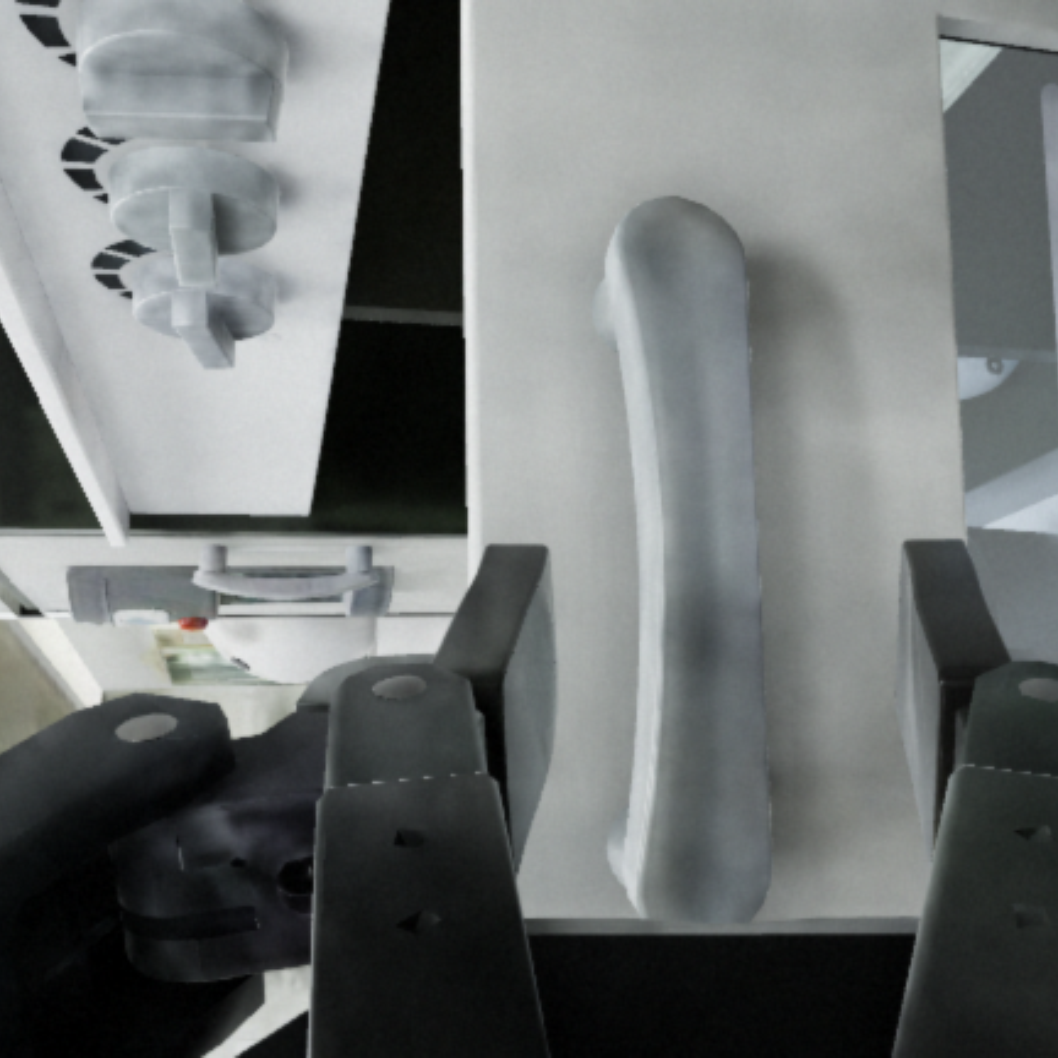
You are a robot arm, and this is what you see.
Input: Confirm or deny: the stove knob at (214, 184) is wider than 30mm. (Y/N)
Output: Y
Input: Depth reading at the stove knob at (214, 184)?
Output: approx. 345mm
